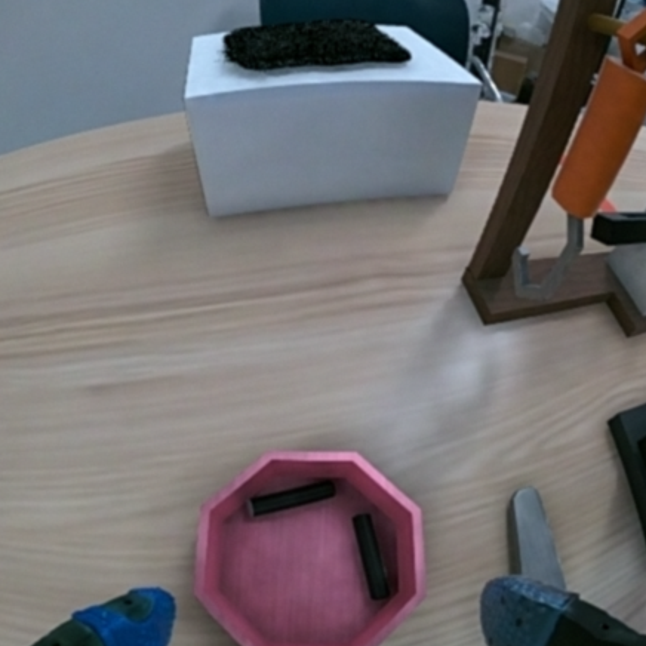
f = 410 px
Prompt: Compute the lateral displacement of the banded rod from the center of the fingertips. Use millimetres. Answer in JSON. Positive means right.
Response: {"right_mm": 121}

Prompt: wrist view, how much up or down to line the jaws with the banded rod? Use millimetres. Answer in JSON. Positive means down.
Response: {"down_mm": -107}

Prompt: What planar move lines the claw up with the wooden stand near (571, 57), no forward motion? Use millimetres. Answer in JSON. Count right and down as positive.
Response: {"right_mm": 81, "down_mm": -159}

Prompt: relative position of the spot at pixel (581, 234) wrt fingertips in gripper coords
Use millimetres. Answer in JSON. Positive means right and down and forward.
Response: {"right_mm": 92, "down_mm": -100, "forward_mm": 40}

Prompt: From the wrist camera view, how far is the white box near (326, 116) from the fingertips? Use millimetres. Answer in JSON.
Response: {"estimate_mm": 197}

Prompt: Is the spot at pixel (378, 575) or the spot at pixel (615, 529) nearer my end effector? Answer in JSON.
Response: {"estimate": "spot at pixel (378, 575)"}

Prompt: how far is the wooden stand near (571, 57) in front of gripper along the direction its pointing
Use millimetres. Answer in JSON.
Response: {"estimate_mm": 21}

